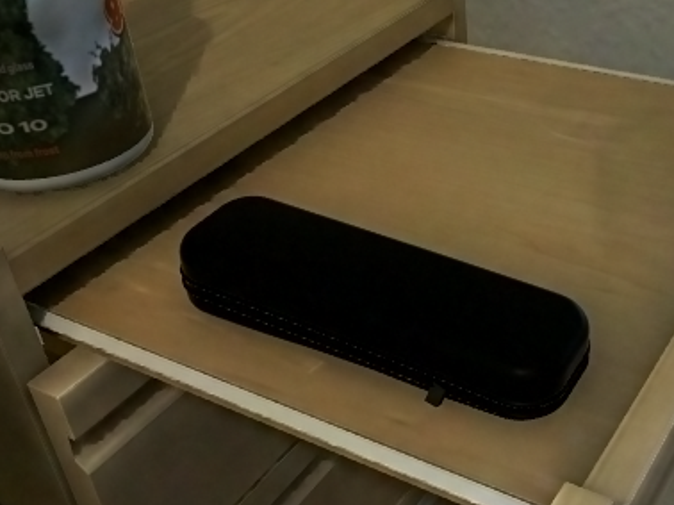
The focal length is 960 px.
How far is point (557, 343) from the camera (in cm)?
35.7
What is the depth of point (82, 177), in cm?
43.4
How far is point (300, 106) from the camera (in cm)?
53.7
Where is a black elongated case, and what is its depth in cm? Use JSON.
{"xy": [505, 320], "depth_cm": 36.5}
